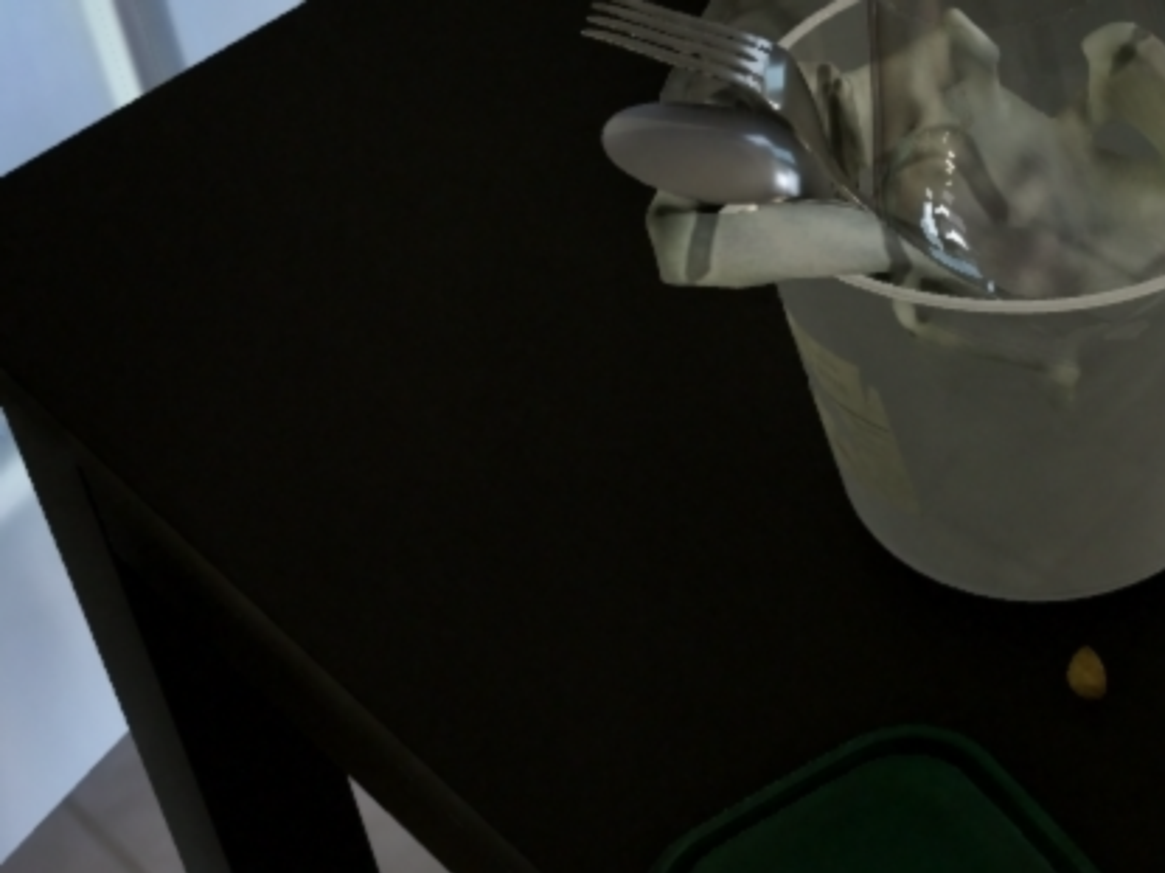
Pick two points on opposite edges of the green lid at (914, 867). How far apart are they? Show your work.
True span: about 10.4 cm
Opposite edges: (654, 867), (1094, 867)
Apparent span = 1094 - 654 = 440 px
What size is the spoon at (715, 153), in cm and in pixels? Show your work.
True span: about 5.3 cm
Opposite edges: (603, 143), (819, 164)
Apparent span = sqrt((819 - 603)^2 + (164 - 143)^2) = 217 px
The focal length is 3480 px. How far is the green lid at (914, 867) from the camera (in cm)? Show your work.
Distance from the camera = focal length * true span / apparent span = 3480 * 10.4 / 440 = 82.3 cm
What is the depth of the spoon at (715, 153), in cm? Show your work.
Distance from the camera = focal length * true span / apparent span = 3480 * 5.3 / 217 = 85.0 cm
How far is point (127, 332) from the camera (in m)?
0.988
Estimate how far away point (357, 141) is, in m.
1.036
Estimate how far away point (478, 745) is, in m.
0.867
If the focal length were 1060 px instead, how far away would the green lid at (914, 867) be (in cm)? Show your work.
Distance from the camera = focal length * true span / apparent span = 1060 * 10.4 / 440 = 25.1 cm
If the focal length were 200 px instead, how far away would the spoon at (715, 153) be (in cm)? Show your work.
Distance from the camera = focal length * true span / apparent span = 200 * 5.3 / 217 = 4.9 cm
